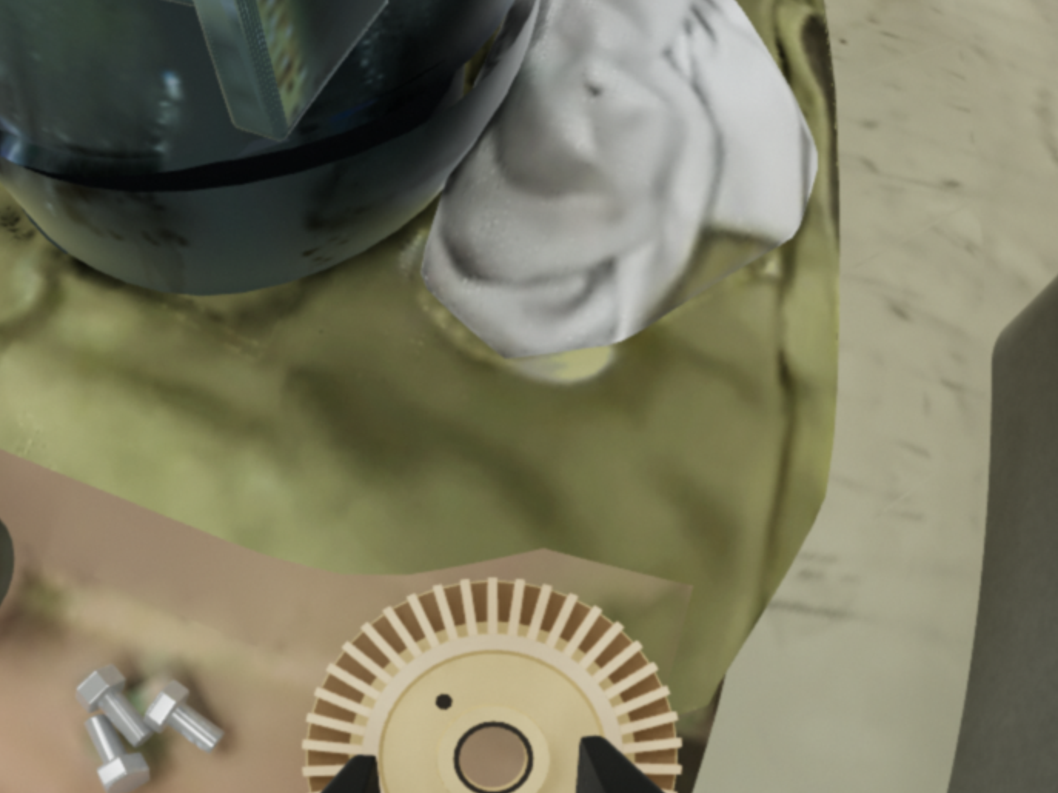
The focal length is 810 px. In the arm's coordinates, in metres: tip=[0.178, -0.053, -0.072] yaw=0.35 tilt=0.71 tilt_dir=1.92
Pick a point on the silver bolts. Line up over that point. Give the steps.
Silver bolts: pixel (130, 773)
Where the gripper would land: (476, 771)
Offset right in the picture ~ -0.056 m
Offset up in the picture ~ -0.003 m
Picture right, in the arm's axes = (cos(yaw), sin(yaw)) = (cos(0.35), sin(0.35)) = (0.939, 0.343)
Picture up, in the arm's axes = (-sin(yaw), cos(yaw)) = (-0.343, 0.939)
Move = offset right * picture right + offset up * picture up = -0.056 * (0.939, 0.343) + (-0.003) * (-0.343, 0.939) = (-0.052, -0.022) m
Goal = tip + move = (0.178, -0.053) + (-0.052, -0.022) = (0.126, -0.075) m
Length of the move = sqrt((-0.052)**2 + (-0.022)**2) = 0.056 m
Lined up already (within 0.02 m)? 0.056 >= 0.02, so no
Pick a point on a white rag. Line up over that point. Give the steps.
White rag: pixel (709, 176)
Where the gripper would land: (476, 771)
Offset right in the picture ~ 0.044 m
Offset up in the picture ~ 0.098 m
Picture right, in the arm's axes = (cos(yaw), sin(yaw)) = (cos(0.35), sin(0.35)) = (0.939, 0.343)
Picture up, in the arm's axes = (-sin(yaw), cos(yaw)) = (-0.343, 0.939)
Move = offset right * picture right + offset up * picture up = 0.044 * (0.939, 0.343) + 0.098 * (-0.343, 0.939) = (0.008, 0.107) m
Goal = tip + move = (0.178, -0.053) + (0.008, 0.107) = (0.186, 0.054) m
Length of the move = sqrt(0.008**2 + 0.107**2) = 0.107 m
Lined up already (within 0.02 m)? 0.107 >= 0.02, so no
